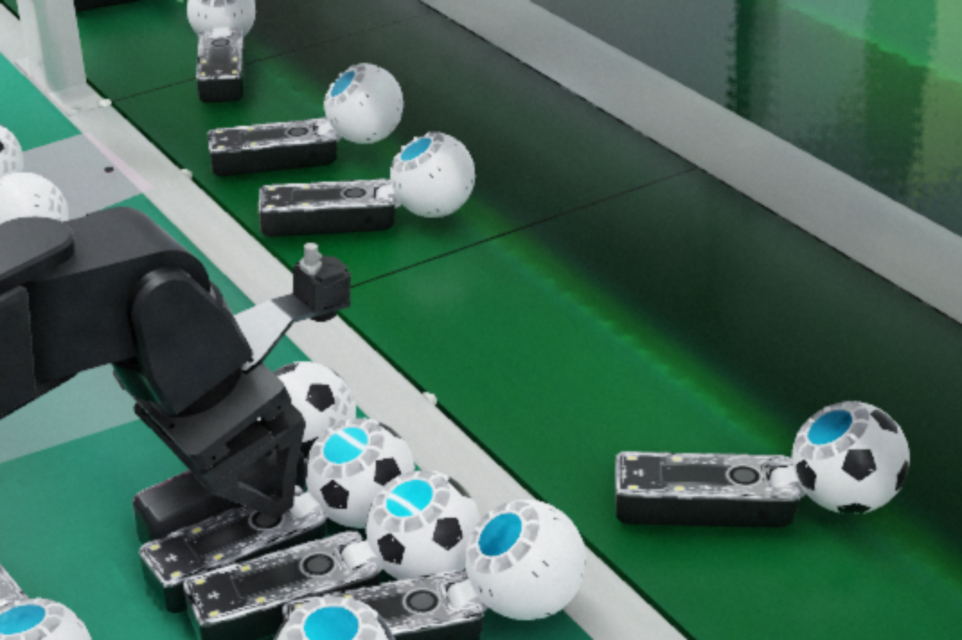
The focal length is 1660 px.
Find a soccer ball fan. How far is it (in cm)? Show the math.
Position in the image: (867, 468)
Edges: (615, 505), (907, 446)
Apparent span = sqrt((907 - 615)^2 + (505 - 446)^2) = 298 px
Physical span: about 17.0 cm
Depth = focal length * physical span / apparent span = 1660 * 17.0 / 298 = 94.7 cm
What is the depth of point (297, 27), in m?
1.64
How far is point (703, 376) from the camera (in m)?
1.12
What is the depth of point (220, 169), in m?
1.39
